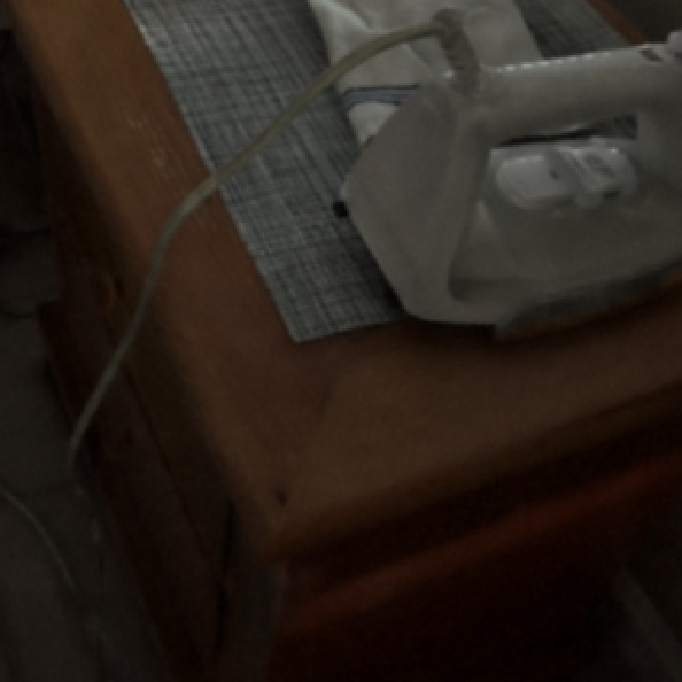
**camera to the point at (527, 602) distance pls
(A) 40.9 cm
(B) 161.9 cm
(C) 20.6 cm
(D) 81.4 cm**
D

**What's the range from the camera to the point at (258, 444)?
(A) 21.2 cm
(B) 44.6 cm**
B

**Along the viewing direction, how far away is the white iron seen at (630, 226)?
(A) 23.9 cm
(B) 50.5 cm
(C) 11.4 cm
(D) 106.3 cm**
B

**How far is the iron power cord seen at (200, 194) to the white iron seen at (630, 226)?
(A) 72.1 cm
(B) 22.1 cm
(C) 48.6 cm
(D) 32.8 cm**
B

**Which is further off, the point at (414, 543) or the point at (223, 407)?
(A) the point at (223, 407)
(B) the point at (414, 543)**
B

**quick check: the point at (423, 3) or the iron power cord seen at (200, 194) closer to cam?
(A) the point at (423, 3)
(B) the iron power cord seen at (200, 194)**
B

